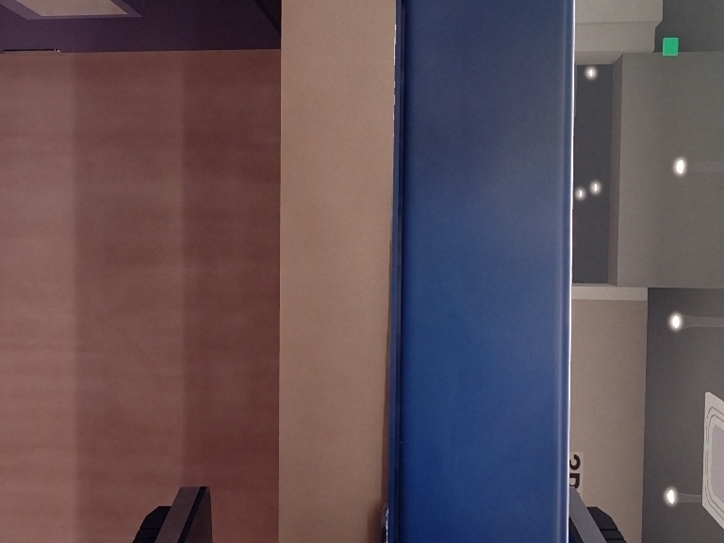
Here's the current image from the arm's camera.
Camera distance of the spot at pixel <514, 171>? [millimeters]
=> Somewhere near 160 millimeters.
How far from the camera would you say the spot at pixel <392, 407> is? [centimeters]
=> 16.4 centimeters or so.
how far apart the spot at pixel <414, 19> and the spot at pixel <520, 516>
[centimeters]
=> I get 10.2 centimeters.
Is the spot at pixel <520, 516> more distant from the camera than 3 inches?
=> Yes
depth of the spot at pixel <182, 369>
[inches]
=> The camera is 23.8 inches from the spot at pixel <182, 369>.
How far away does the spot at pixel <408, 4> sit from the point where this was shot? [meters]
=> Looks like 0.164 meters.
